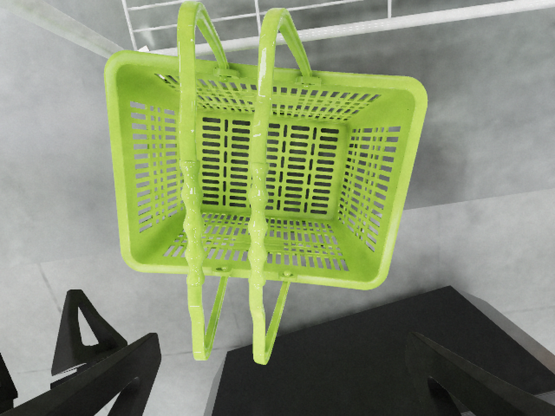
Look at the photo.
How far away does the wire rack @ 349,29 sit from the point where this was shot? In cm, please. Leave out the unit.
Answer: 30.7
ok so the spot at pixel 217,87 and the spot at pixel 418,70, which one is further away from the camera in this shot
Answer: spot at pixel 418,70
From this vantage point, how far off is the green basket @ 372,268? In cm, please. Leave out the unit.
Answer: 33.2
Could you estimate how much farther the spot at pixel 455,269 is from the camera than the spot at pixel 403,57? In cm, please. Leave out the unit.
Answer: 10.7
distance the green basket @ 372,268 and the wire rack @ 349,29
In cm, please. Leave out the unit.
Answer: 31.0
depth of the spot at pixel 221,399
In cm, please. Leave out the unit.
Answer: 43.1
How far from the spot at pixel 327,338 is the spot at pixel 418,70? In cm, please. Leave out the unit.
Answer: 51.0
